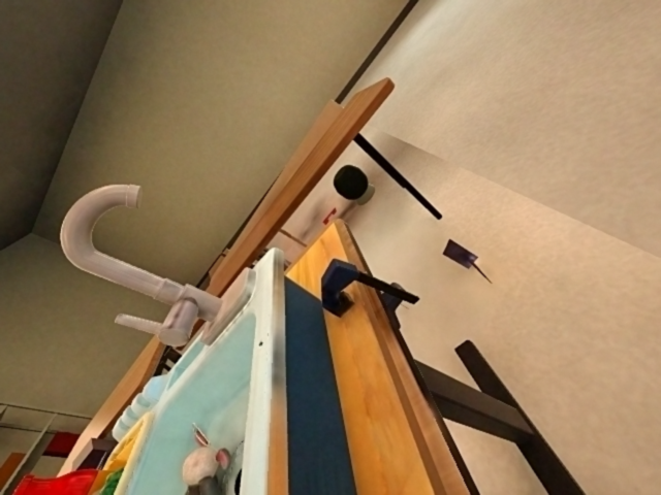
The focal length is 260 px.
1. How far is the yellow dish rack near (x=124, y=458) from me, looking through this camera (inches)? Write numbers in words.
twelve inches
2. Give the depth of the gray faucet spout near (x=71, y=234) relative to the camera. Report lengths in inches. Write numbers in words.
nine inches
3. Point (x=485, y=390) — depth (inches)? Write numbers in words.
twenty-seven inches
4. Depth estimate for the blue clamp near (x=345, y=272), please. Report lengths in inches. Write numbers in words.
nine inches
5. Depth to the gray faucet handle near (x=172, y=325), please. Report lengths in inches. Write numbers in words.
nine inches
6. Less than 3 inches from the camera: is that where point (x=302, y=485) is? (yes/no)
no
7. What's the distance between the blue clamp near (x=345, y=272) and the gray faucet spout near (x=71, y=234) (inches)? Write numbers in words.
nine inches
